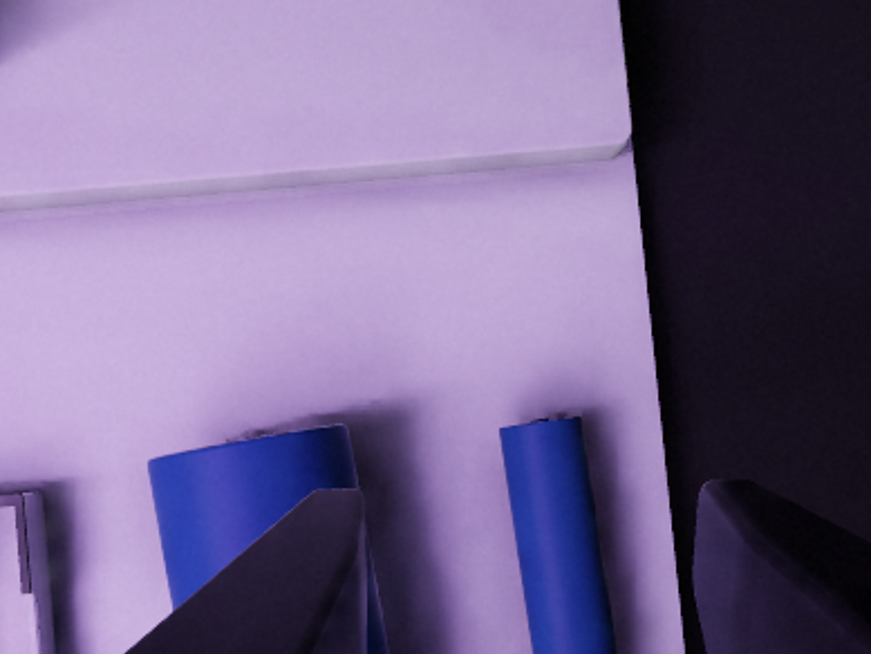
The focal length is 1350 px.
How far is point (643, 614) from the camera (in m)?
0.240
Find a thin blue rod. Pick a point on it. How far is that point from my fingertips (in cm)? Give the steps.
Where the fingertips would meet: at (530, 545), depth ≈ 11.3 cm
Thin blue rod: at (576, 570), depth ≈ 22.5 cm
Forward = object depth − fingertip depth = 22.5 − 11.3 = 11.2 cm
Right of the fingertips ≈ 1.2 cm
Down from the fingertips ≈ 1.8 cm
Distance = √(forward² + right² + down²) = √(11.2² + 1.2² + 1.8²) = 11.4 cm
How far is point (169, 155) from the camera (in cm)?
22.6
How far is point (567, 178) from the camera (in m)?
0.243
